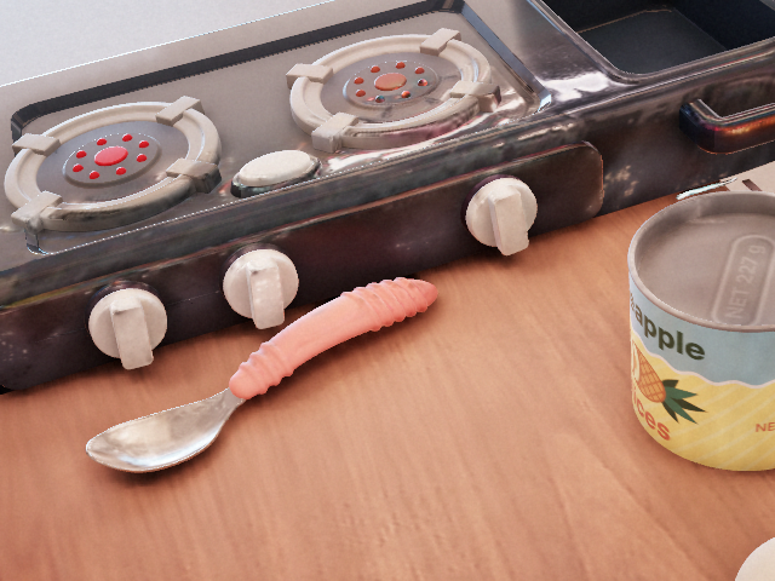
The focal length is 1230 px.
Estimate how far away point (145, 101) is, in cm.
51.3
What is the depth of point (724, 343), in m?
0.34
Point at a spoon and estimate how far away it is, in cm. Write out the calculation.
Location: (205, 423)
Endpoints: (109, 467), (428, 282)
Apparent span = sqrt((428 - 109)^2 + (467 - 282)^2) = 369 px
Actual span: about 12.7 cm
Distance = focal length * actual span / apparent span = 1230 * 12.7 / 369 = 42.3 cm
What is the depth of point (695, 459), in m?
0.37
